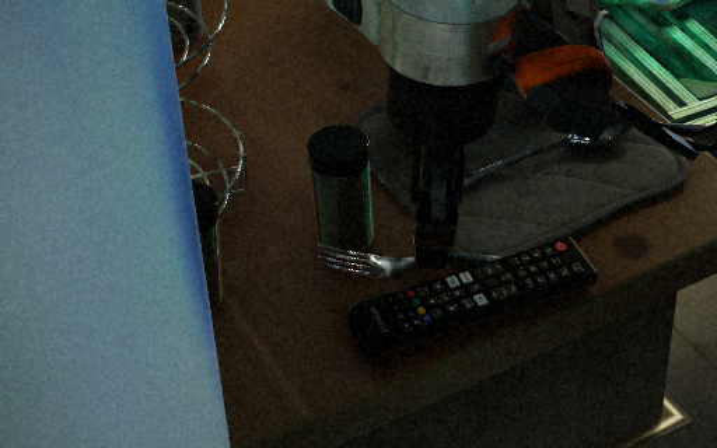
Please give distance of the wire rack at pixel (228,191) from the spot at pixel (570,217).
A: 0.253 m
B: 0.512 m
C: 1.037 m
A: 0.253 m
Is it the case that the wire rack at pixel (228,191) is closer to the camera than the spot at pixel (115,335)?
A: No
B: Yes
A: No
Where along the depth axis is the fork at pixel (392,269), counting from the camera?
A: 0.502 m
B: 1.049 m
B: 1.049 m
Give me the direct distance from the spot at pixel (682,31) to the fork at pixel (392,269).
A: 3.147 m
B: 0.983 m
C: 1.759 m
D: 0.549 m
D: 0.549 m
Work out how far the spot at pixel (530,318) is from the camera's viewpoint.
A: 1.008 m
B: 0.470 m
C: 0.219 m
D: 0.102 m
A: 1.008 m
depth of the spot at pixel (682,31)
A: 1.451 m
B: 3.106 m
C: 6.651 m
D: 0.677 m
A: 1.451 m
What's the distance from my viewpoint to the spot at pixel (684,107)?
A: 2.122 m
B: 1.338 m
B: 1.338 m
